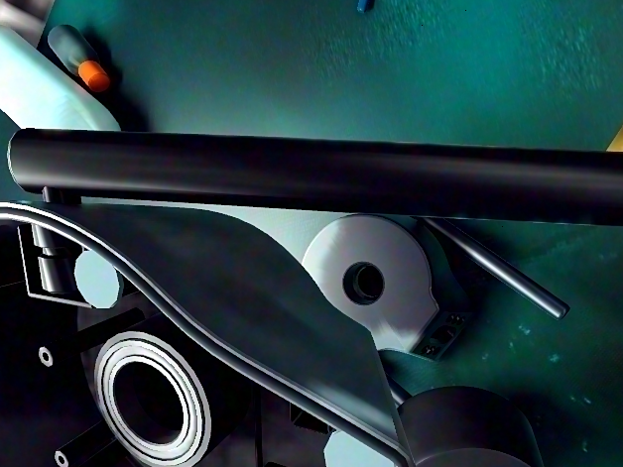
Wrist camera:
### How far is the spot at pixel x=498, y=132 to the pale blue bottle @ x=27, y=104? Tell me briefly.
I get 18.8 inches.

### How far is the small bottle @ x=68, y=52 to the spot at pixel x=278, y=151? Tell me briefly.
I get 21.3 inches.

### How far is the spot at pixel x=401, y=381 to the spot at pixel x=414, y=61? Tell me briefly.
I get 11.5 inches.

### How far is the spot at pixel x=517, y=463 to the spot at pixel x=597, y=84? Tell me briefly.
I get 11.4 inches.

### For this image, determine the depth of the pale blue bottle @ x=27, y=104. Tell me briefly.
Estimated at 18.4 inches.

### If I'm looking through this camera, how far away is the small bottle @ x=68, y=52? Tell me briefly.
Its depth is about 20.0 inches.

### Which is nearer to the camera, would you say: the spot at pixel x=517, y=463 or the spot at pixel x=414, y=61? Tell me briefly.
The spot at pixel x=517, y=463, it seems.

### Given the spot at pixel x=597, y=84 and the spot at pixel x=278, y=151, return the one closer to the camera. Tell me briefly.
Going with the spot at pixel x=278, y=151.

